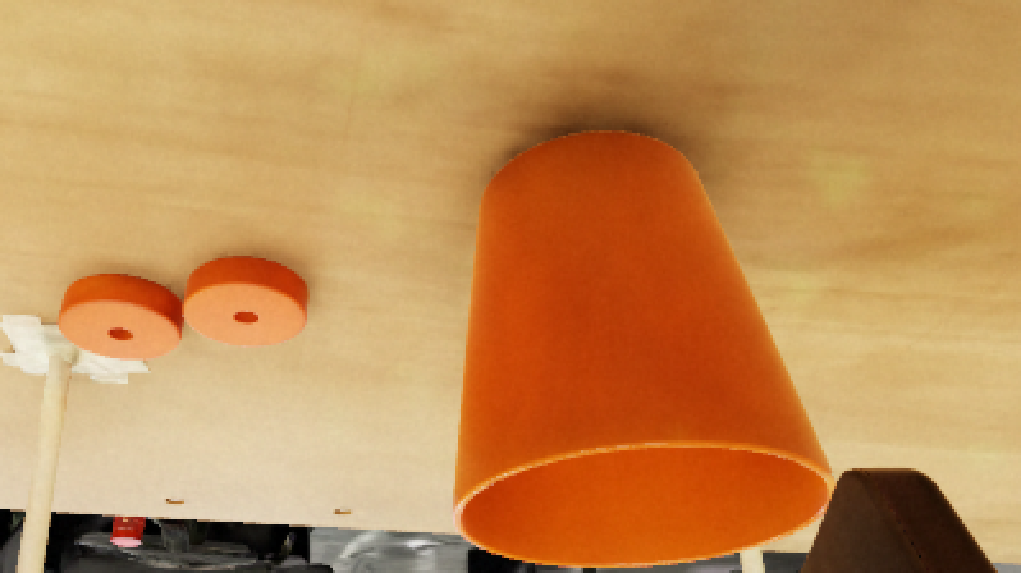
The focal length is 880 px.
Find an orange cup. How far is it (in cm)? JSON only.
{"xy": [589, 425], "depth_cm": 15.6}
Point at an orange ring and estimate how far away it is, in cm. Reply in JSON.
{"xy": [136, 318], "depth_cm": 26.2}
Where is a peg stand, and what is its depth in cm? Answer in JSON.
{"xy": [24, 336], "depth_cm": 28.6}
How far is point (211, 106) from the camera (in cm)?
20.5
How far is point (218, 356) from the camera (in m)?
0.30
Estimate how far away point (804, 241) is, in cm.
24.8
